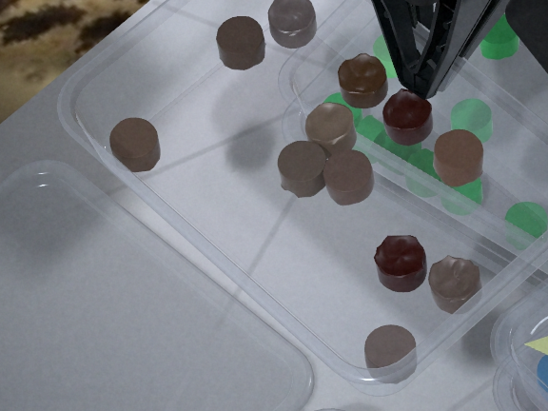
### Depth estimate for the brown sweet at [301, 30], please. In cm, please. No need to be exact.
92 centimetres

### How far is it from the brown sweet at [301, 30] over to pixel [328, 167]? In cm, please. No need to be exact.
6 centimetres

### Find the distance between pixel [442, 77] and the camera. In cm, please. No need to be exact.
88 centimetres

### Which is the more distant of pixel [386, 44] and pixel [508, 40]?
pixel [508, 40]

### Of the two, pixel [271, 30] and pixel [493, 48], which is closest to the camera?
pixel [271, 30]

